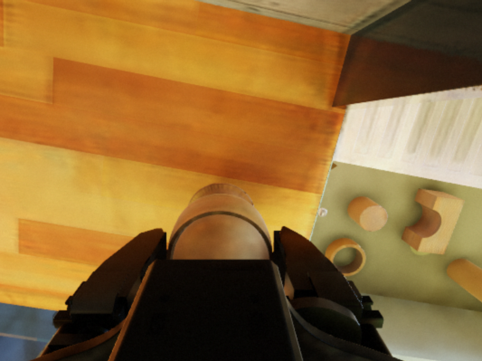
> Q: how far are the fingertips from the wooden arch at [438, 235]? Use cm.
27.1 cm
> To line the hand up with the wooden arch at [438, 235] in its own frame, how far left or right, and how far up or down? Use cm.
Right 22.0 cm, then down 7.7 cm
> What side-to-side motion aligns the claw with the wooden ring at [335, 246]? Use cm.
Right 12.3 cm
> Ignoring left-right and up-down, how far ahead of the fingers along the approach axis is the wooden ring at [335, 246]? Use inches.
6.0 in
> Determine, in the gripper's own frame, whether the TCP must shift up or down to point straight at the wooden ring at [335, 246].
Down
